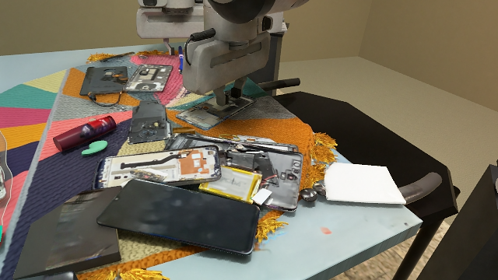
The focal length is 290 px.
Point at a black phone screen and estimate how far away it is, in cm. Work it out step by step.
Location: (169, 215)
Edges: (112, 200), (256, 230)
Span in pixels = √((256 − 112)² + (230 − 200)²) = 147 px
Real span ≈ 15.9 cm
Distance from the camera = focal length × real span ÷ span in pixels = 290 × 15.9 ÷ 147 = 31.4 cm
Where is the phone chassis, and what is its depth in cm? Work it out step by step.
Location: (191, 168)
Edges: (93, 177), (220, 162)
Span in pixels = √((220 − 93)² + (177 − 162)²) = 128 px
Real span ≈ 15.8 cm
Distance from the camera = focal length × real span ÷ span in pixels = 290 × 15.8 ÷ 128 = 35.8 cm
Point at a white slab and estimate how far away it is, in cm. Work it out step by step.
Location: (379, 190)
Edges: (323, 180), (396, 185)
Span in pixels = √((396 − 323)² + (185 − 180)²) = 73 px
Real span ≈ 9.4 cm
Distance from the camera = focal length × real span ÷ span in pixels = 290 × 9.4 ÷ 73 = 37.3 cm
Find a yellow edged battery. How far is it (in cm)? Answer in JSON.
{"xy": [233, 184], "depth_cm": 35.6}
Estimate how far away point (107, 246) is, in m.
0.270
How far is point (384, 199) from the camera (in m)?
0.357
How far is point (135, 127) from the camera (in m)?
0.472
